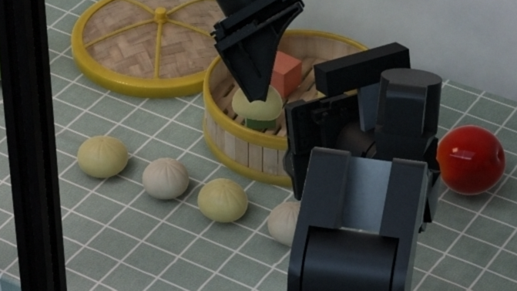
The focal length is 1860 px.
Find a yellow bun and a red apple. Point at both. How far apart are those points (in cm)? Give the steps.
Yellow bun: at (260, 112), depth ≈ 198.2 cm
Red apple: at (484, 162), depth ≈ 201.3 cm
Offset across the image ≈ 24.7 cm
Depth offset = 201.3 − 198.2 = 3.1 cm
Distance = √(offset across the image² + depth offset²) = √(24.7² + 3.1²) = 24.9 cm
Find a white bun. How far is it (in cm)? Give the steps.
Pixel: (172, 176)
Opposite edges: (142, 178), (188, 178)
Span in the image = 188 − 142 = 46 px
Real span ≈ 5.1 cm
Distance from the camera = focal length × real span / span in the image = 1860 × 5.1 / 46 = 206.2 cm
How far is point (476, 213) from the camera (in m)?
2.037
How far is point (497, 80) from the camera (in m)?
2.203
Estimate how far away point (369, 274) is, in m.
1.399
